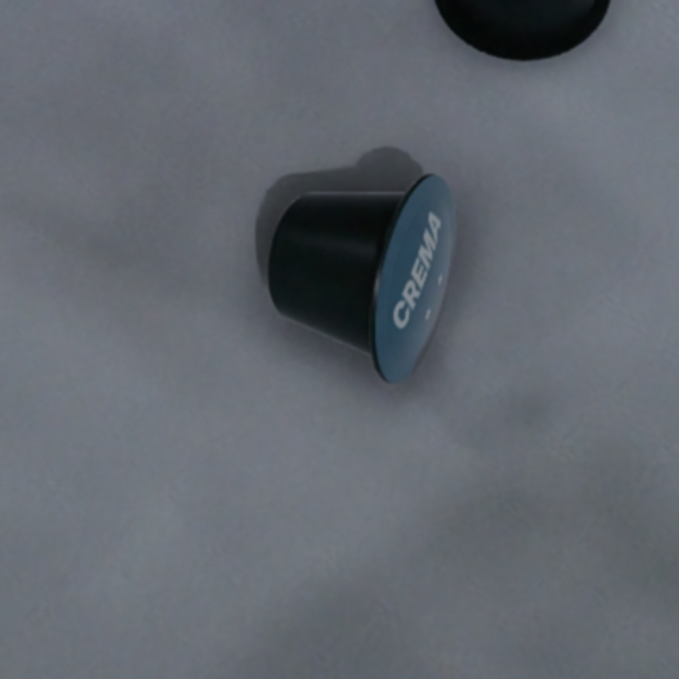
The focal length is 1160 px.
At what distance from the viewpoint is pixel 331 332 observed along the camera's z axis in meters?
0.210

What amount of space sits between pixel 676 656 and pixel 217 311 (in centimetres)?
10.6

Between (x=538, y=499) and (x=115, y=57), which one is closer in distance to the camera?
(x=538, y=499)

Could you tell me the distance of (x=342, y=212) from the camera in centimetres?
20.5

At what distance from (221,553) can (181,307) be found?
49mm

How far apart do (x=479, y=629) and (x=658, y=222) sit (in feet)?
0.290

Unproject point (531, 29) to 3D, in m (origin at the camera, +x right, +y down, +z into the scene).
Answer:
(0.040, -0.065, 0.240)

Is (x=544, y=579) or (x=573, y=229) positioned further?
(x=573, y=229)

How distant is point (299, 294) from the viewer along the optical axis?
0.207 meters

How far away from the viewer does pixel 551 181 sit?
0.776 feet

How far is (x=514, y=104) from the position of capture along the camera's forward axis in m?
0.242

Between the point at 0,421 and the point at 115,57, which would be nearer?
the point at 0,421

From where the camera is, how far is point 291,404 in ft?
0.730

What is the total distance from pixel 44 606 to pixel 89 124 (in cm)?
9.9

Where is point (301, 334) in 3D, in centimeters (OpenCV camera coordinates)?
(-0.8, -0.1, 22.7)

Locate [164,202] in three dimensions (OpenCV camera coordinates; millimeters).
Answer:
(-36, -28, 237)

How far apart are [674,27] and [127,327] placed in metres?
0.133

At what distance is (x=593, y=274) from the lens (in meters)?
0.230

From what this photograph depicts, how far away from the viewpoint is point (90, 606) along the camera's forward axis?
0.211 meters

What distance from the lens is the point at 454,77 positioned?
9.63 inches

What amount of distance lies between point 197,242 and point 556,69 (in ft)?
0.278
